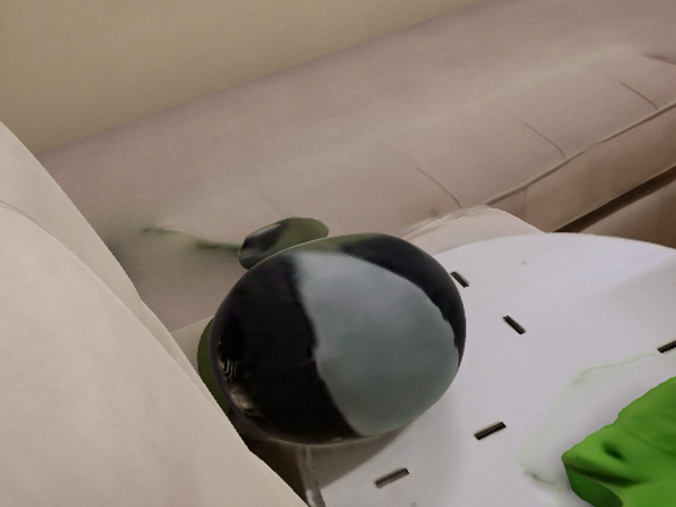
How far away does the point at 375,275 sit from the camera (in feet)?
1.744

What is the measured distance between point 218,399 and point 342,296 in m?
0.185

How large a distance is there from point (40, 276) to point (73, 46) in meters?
1.009

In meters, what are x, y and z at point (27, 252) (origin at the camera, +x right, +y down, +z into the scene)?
(-0.116, 0.000, 0.255)

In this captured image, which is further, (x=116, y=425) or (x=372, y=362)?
(x=372, y=362)

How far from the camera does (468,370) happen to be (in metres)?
0.627

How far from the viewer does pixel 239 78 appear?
1.319 m

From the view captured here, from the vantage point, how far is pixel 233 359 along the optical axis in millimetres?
518

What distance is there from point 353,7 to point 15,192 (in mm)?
1184

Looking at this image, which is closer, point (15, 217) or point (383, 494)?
point (15, 217)

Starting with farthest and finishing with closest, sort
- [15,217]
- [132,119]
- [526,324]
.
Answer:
[132,119] > [526,324] > [15,217]

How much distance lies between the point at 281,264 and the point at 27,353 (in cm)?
34.3

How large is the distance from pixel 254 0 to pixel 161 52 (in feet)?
0.645

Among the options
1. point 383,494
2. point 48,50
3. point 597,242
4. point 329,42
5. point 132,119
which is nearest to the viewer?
point 383,494

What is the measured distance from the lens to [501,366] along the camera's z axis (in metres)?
0.626

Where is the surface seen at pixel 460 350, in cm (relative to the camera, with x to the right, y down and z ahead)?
(9.8, 7.7, 54.8)

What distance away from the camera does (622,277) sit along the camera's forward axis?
27.67 inches

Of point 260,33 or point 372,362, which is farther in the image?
point 260,33

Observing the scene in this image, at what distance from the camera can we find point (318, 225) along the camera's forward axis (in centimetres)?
63.4

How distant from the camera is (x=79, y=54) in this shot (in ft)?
3.751

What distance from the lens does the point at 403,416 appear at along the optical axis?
1.711 ft

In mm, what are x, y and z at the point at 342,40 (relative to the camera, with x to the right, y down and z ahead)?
(9, -435, 1401)

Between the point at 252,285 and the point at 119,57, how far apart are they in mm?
800
